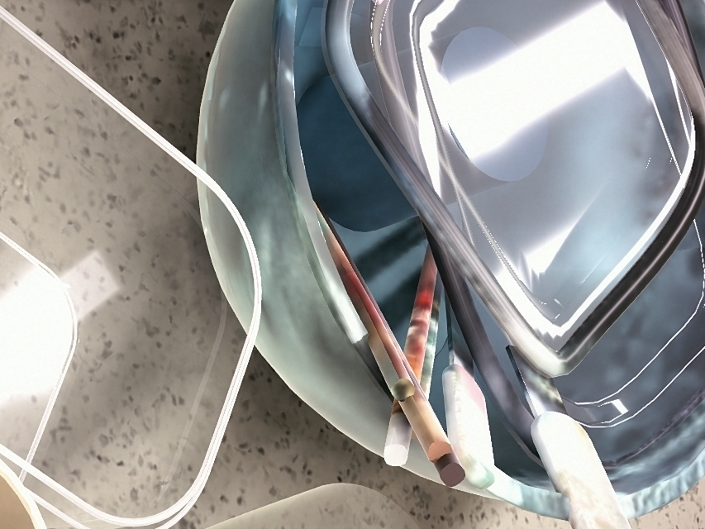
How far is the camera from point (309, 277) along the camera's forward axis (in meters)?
0.758

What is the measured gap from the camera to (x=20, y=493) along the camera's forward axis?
664 mm

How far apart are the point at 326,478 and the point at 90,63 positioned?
175 millimetres

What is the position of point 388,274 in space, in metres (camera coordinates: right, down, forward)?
(0.014, 0.004, 0.923)

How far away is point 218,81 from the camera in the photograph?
802 millimetres

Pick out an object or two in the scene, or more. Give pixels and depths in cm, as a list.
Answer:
- clear kitchenware (521, 196): 83.0 cm
- brown-tipped stick (448, 463): 67.7 cm

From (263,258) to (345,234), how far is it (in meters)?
0.138

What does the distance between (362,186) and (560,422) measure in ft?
0.401

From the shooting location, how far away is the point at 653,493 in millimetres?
837

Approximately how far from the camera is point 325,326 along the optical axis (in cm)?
76.4

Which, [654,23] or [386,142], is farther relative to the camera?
[654,23]

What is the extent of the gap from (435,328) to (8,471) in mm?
201

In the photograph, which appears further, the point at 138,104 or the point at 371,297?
the point at 138,104

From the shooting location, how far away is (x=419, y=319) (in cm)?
80.8

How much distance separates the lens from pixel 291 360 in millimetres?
798

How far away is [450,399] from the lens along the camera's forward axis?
0.782m

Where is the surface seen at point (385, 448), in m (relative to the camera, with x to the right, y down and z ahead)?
(0.010, 0.054, 0.701)

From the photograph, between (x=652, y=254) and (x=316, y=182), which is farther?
(x=316, y=182)
